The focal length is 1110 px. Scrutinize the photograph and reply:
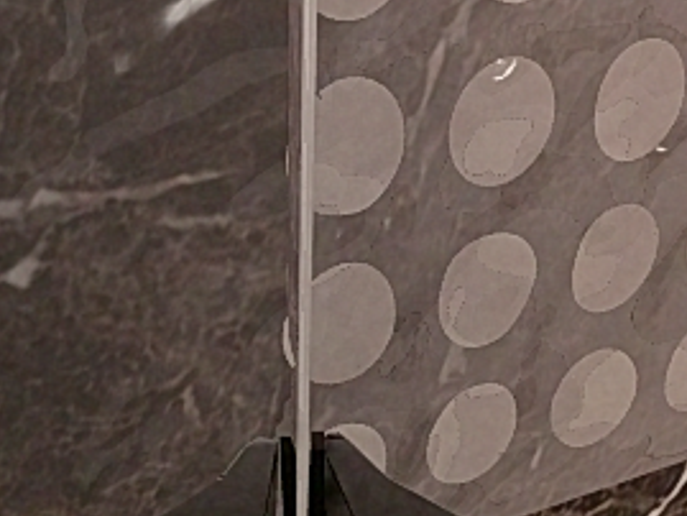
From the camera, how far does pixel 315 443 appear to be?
0.17 meters

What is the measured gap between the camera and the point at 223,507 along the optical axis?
134 millimetres

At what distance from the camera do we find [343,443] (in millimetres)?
171

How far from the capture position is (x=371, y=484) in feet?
0.47

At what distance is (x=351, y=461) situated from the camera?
15.7cm
